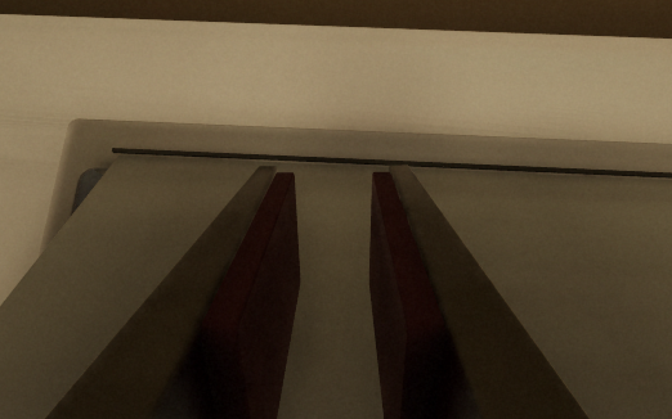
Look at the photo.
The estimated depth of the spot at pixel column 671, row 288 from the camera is 11.0 centimeters.
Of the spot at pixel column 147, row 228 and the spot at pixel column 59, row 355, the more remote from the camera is the spot at pixel column 147, row 228.
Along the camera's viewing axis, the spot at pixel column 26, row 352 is 9.3 centimeters out.
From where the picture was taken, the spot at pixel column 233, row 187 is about 14.0 centimeters away.
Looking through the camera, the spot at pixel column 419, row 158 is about 15.1 centimeters away.
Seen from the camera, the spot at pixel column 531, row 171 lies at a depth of 14.9 centimeters.
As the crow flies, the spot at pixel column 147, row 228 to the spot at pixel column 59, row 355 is 4.4 centimeters.
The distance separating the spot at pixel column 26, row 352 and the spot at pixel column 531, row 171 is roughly 16.6 centimeters.
